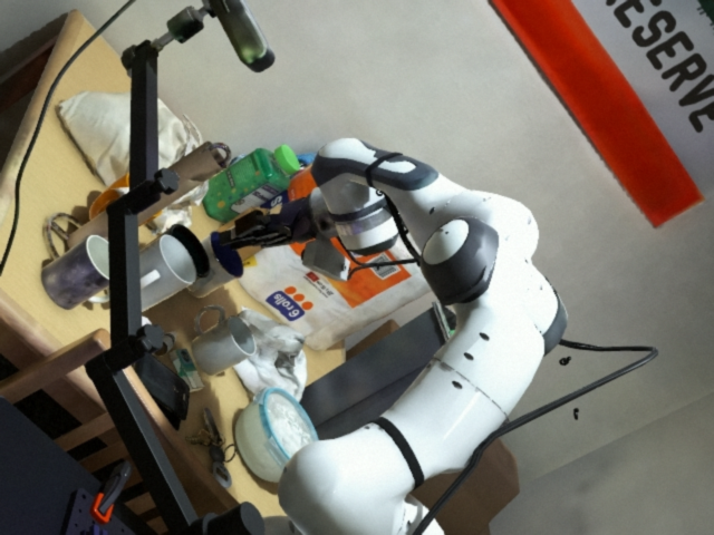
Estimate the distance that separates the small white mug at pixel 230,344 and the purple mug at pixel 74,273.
~0.36 meters.

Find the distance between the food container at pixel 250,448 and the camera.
~1.97 meters.

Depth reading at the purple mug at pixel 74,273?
~1.73 meters.

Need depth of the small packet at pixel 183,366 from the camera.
~1.96 meters.

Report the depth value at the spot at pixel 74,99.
~2.05 meters.

